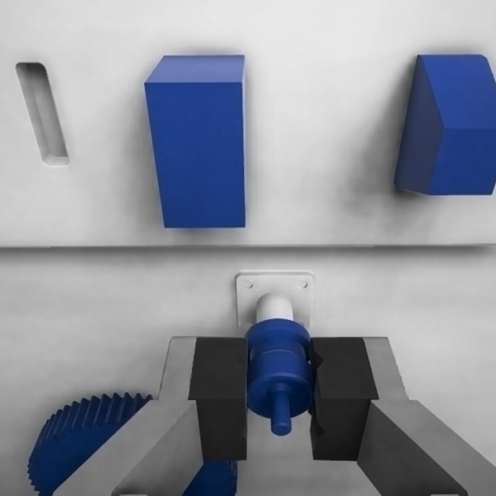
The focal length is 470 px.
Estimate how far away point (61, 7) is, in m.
0.068
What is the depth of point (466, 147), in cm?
6.4
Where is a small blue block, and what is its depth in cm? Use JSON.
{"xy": [444, 151], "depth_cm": 6.4}
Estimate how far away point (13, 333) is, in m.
0.119
